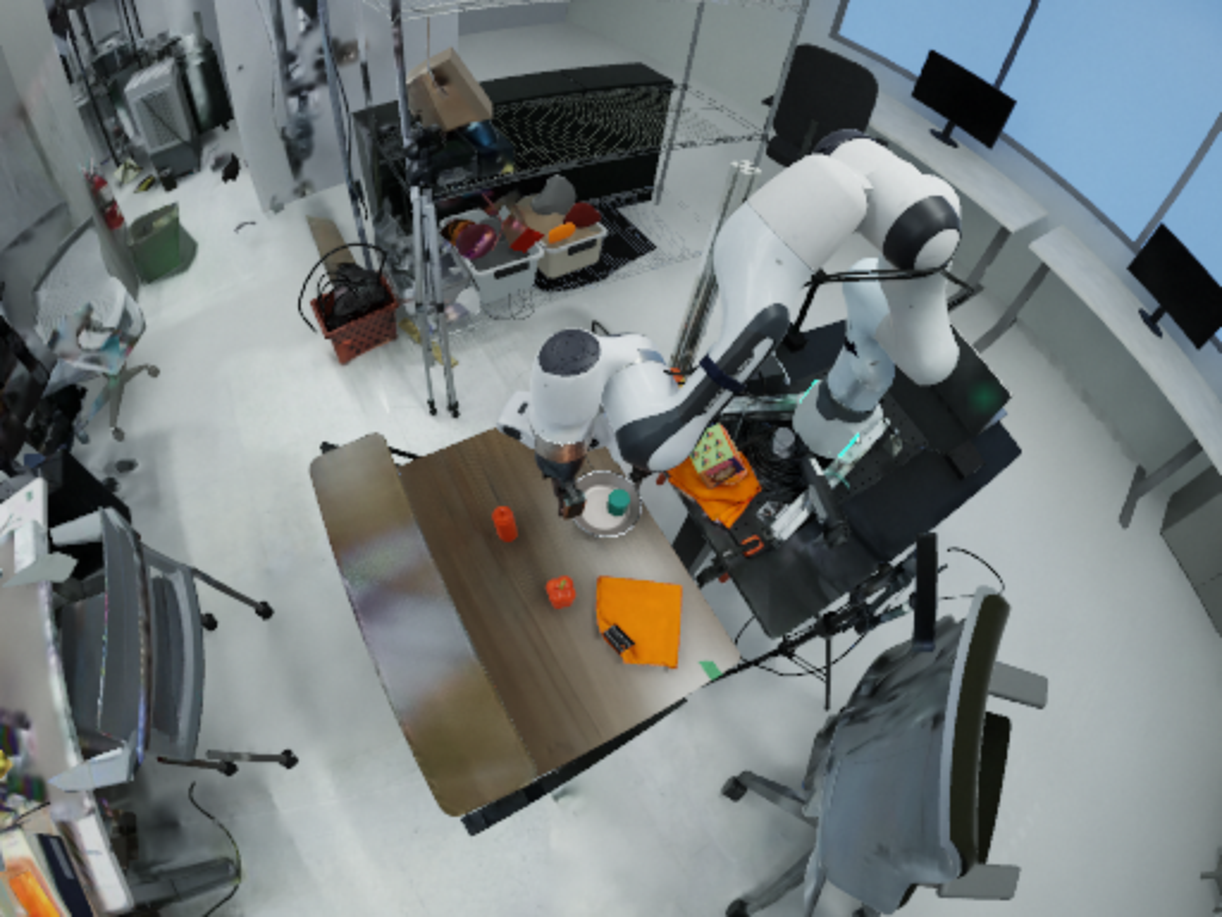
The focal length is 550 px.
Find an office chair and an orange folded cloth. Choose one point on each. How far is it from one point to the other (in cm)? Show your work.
Office chair: pixel (879, 794), depth ≈ 74.7 cm
Orange folded cloth: pixel (624, 605), depth ≈ 91.4 cm
Difference in the image plane ≈ 54.9 cm
Depth difference = 91.4 - 74.7 = 16.7 cm
Straight-line distance = √(difference in the image plane² + depth difference²) = √(54.9² + 16.7²) = 57.4 cm
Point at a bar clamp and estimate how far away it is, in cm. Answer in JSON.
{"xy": [702, 581], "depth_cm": 103.9}
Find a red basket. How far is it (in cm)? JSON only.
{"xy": [340, 311], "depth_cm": 179.8}
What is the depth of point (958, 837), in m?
0.437
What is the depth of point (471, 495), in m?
1.008
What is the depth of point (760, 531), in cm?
102.1
